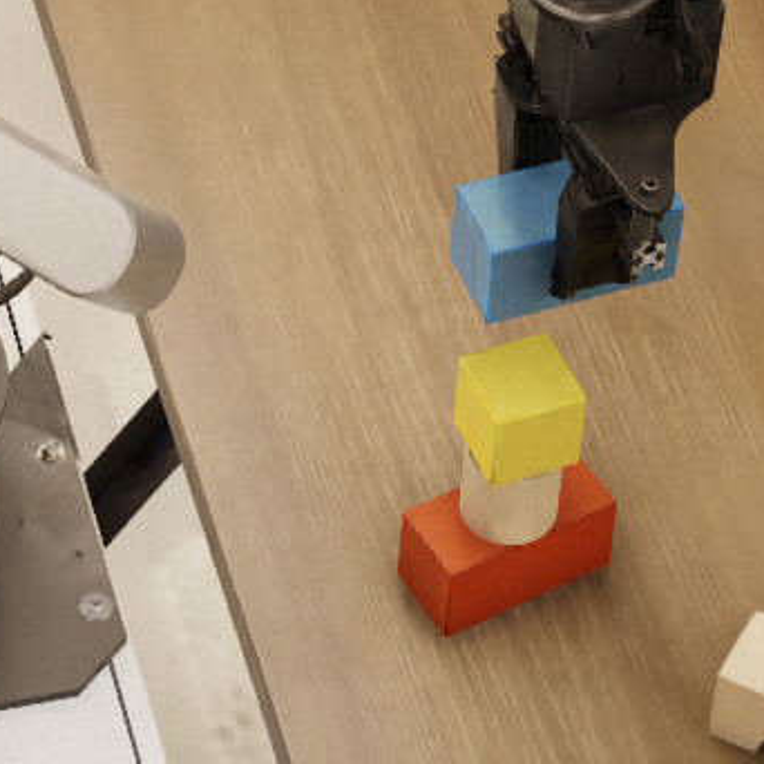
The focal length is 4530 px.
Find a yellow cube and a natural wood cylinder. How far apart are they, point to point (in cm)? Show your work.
Yellow cube: pixel (523, 398), depth ≈ 133.6 cm
Natural wood cylinder: pixel (483, 503), depth ≈ 136.4 cm
Gap in the image plane ≈ 3.5 cm
Depth gap = 136.4 - 133.6 = 2.8 cm
Total distance = sqrt(gap in the image plane^2 + depth gap^2) = sqrt(3.5^2 + 2.8^2) = 4.5 cm
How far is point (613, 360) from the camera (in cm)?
146.9
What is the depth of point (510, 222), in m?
1.317
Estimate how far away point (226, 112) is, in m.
1.540
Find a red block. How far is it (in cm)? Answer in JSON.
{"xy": [430, 561], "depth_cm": 137.5}
